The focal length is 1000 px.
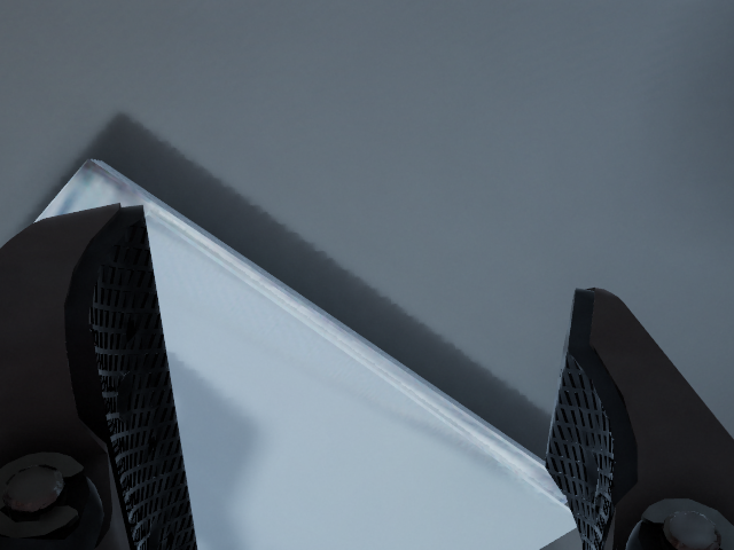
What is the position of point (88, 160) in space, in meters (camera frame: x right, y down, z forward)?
(-0.056, -0.023, 0.202)

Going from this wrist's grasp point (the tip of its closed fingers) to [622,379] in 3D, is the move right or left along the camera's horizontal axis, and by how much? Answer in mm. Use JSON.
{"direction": "right", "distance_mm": 29}

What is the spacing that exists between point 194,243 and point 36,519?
0.439 feet

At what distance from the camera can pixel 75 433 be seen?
0.300ft

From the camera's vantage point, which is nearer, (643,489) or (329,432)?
(643,489)

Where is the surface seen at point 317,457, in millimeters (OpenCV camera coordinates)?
(-13, 46, 253)

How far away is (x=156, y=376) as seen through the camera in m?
0.12

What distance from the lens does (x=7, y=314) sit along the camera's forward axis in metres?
0.09

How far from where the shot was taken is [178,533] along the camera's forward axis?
0.13 metres

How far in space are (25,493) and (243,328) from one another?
0.14 m

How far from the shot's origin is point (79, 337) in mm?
92

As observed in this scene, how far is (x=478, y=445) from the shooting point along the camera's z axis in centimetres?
25.2

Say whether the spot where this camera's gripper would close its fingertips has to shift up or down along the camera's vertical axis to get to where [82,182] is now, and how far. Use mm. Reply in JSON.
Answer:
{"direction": "up", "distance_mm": 23}

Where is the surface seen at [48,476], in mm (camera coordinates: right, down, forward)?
(-27, 17, 84)

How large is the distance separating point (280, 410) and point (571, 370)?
13.4 centimetres

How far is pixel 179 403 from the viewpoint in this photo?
0.24 metres

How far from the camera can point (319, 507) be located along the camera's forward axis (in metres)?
0.27

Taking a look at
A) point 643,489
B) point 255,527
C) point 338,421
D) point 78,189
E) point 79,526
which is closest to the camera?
point 79,526

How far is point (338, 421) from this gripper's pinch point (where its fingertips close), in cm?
10.9

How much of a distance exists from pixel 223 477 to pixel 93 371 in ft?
0.57

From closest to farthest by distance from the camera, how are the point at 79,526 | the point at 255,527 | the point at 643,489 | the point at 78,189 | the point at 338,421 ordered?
the point at 79,526, the point at 643,489, the point at 78,189, the point at 338,421, the point at 255,527

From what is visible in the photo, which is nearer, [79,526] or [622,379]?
[79,526]

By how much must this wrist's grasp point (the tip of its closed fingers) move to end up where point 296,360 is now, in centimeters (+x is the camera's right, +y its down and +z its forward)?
(-1.6, 1.5, 9.2)

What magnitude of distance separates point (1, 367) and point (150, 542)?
0.04 meters

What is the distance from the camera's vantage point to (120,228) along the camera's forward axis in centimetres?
10.2

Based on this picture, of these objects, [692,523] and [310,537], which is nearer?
[692,523]
